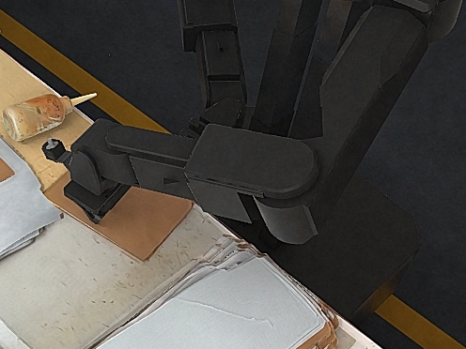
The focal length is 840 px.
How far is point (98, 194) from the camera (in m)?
1.237
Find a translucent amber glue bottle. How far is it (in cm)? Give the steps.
Pixel: (37, 110)
Endpoints: (4, 126), (65, 106)
Size in pixels = sqrt((65 - 4)**2 + (126 - 106)**2) = 64 px
Actual size ~ 11.0 cm
Depth = focal length * actual size / size in pixels = 840 * 11.0 / 64 = 144.4 cm
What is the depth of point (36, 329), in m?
1.238
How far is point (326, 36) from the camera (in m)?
1.464
